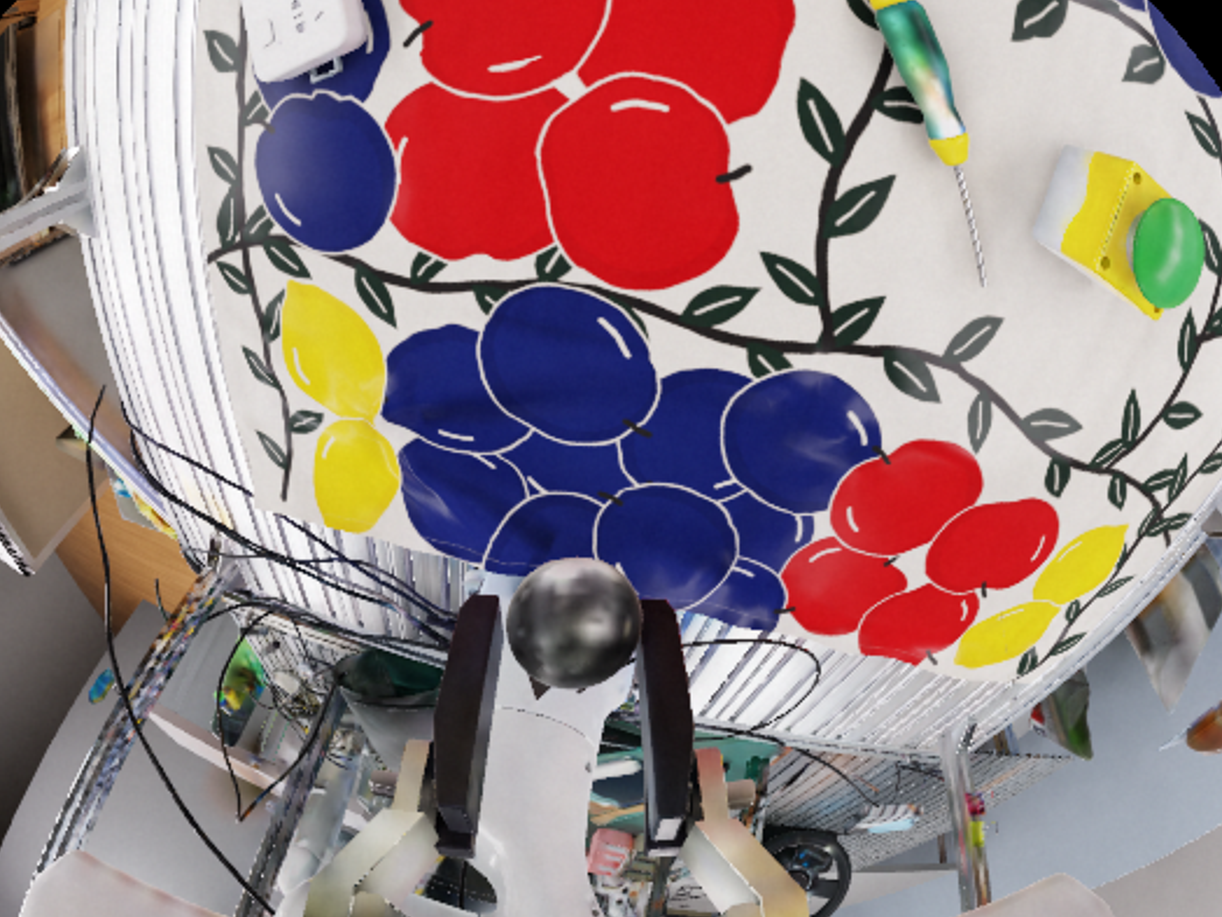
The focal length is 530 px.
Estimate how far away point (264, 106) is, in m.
0.229
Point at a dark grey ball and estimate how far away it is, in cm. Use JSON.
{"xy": [595, 614], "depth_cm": 11.1}
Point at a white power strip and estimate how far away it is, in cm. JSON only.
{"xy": [329, 1], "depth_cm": 16.4}
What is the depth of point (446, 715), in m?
0.099
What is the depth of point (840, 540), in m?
0.393
